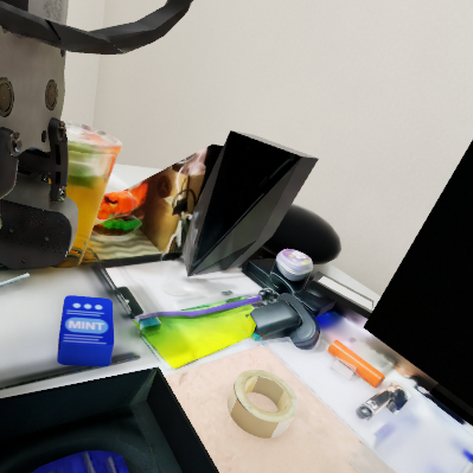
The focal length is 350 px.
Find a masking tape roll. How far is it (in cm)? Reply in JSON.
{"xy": [238, 409], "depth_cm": 28.6}
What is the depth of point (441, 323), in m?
0.396
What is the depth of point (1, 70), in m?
0.121
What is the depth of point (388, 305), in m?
0.437
